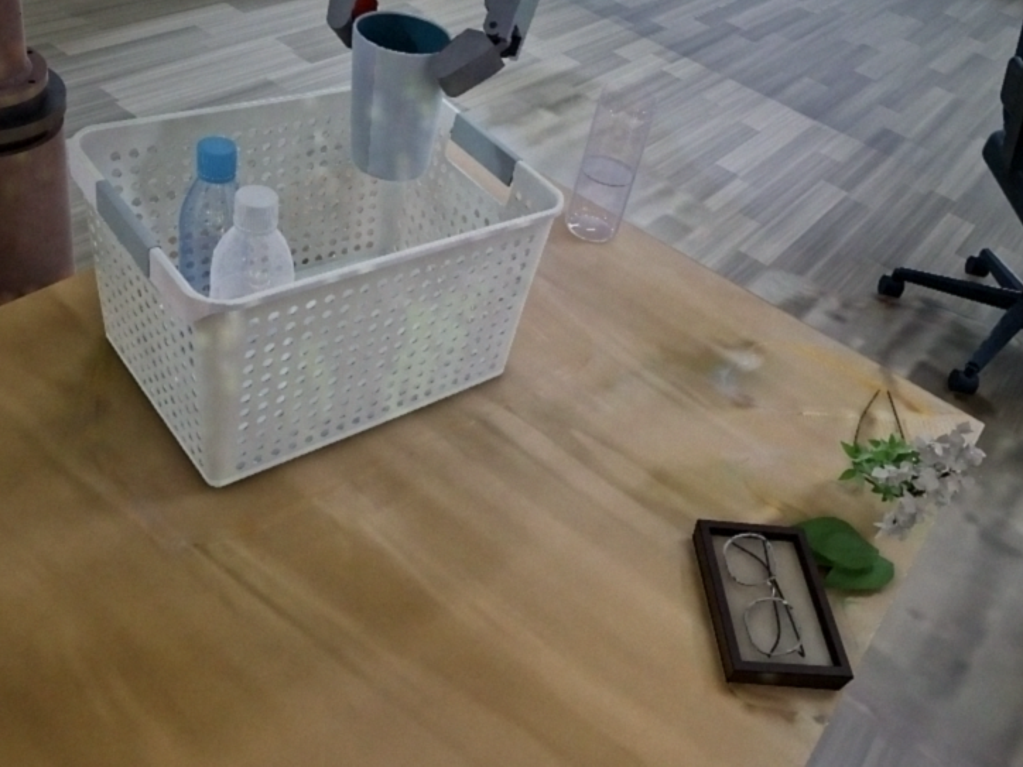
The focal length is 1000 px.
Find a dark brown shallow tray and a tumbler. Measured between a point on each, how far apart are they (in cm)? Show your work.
Dark brown shallow tray: pixel (811, 595), depth ≈ 85.6 cm
Tumbler: pixel (394, 43), depth ≈ 82.3 cm
Difference across the image ≈ 58.1 cm
Depth difference = 85.6 - 82.3 = 3.3 cm
Straight-line distance = sqrt(difference across the image^2 + depth difference^2) = sqrt(58.1^2 + 3.3^2) = 58.2 cm
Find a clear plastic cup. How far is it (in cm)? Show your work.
Location: (619, 139)
Edge pixels: (588, 239), (633, 83)
Size in the image = sqrt((633 - 588)^2 + (239 - 83)^2) = 162 px
Physical size ≈ 19.4 cm
Distance = focal length * physical size / size in the image = 1000 * 19.4 / 162 = 119.8 cm
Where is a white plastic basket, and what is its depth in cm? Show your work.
Location: (346, 346)
Edge pixels: (103, 317), (553, 218)
Size in the image = sqrt((553 - 103)^2 + (317 - 218)^2) = 461 px
Physical size ≈ 40.2 cm
Distance = focal length * physical size / size in the image = 1000 * 40.2 / 461 = 87.2 cm
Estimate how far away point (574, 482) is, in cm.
92.0
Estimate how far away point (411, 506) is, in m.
0.86
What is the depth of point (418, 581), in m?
0.80
